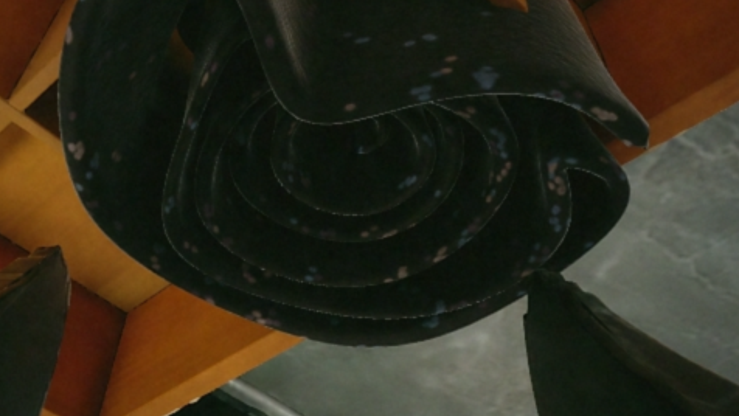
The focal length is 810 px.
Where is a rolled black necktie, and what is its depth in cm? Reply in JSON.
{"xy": [410, 154], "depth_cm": 16.2}
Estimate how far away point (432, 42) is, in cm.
13.2
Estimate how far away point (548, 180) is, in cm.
13.6
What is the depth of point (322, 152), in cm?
17.4
